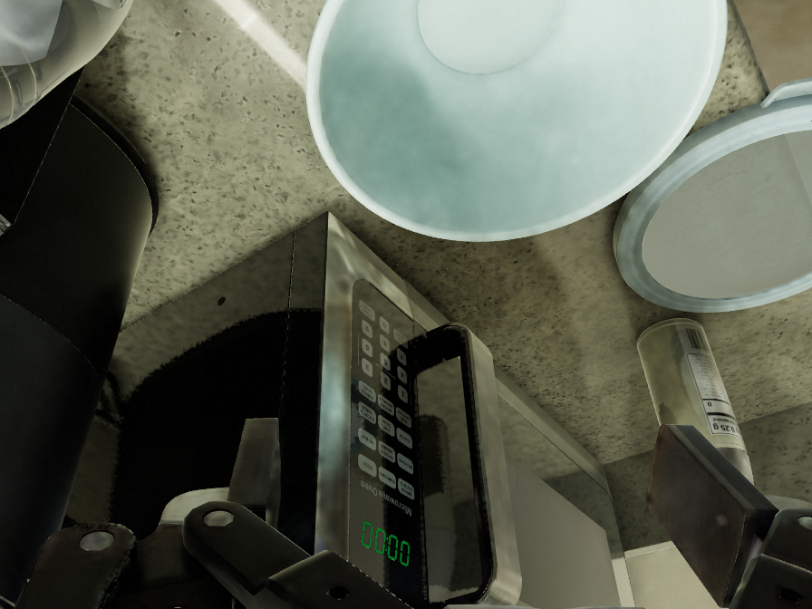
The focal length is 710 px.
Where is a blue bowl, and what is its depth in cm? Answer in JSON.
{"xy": [496, 94], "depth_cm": 40.2}
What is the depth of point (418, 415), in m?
0.46
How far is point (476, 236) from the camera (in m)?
0.40
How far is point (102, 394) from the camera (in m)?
0.56
